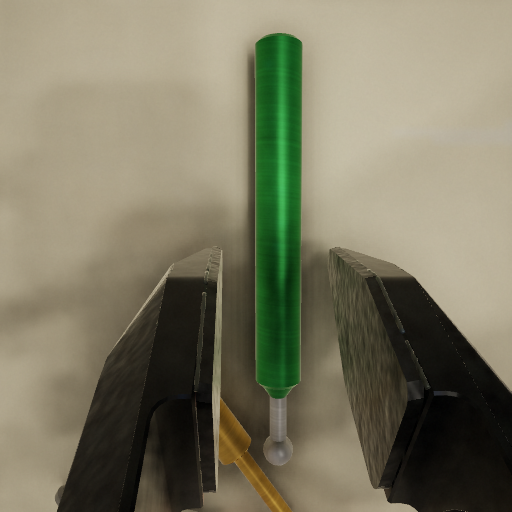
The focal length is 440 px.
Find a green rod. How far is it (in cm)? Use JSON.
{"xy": [276, 146], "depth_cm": 10.6}
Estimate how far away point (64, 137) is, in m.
0.115
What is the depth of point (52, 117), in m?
0.114
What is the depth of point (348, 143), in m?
0.119
